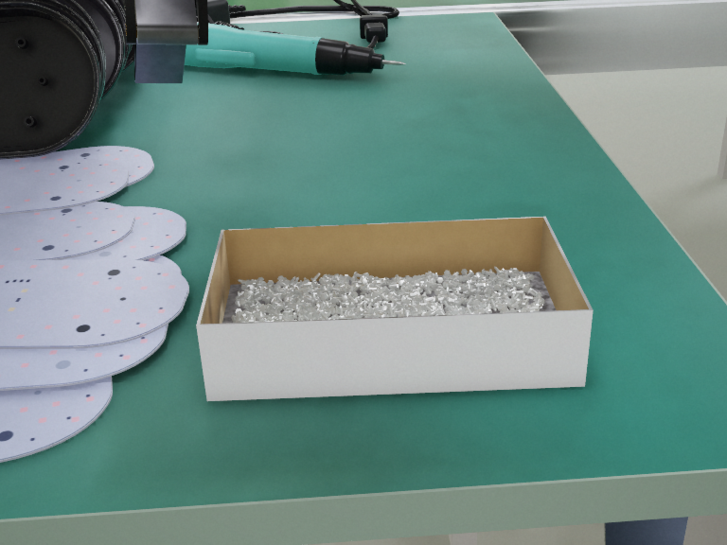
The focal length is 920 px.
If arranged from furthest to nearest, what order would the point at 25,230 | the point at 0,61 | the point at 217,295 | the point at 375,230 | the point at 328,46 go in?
the point at 328,46 > the point at 0,61 > the point at 25,230 > the point at 375,230 > the point at 217,295

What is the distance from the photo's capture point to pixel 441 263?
0.52 metres

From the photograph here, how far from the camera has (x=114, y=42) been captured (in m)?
0.82

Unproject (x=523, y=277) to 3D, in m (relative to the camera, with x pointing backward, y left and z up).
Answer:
(-0.503, -0.087, -0.003)

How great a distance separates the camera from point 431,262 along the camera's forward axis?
1.691 ft

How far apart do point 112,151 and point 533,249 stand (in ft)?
1.20

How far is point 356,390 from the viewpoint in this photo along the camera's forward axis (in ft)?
1.44

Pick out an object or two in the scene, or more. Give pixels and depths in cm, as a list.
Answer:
- white circuit board (115, 290): 51.9 cm
- teal electric screwdriver (287, 56): 87.1 cm

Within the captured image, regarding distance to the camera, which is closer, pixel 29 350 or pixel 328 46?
pixel 29 350

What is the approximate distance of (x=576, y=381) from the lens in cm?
43.8

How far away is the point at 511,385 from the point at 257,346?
12.2 centimetres

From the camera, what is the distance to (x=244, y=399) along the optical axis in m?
0.44

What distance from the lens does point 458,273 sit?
51.0 cm

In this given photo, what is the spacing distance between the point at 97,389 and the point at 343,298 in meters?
0.13

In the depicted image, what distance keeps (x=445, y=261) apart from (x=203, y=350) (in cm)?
15.6

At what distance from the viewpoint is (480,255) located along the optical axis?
51.4 centimetres

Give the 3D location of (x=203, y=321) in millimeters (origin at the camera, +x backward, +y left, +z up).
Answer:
(-430, 74, -23)

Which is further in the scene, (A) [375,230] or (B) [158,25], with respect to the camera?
(A) [375,230]
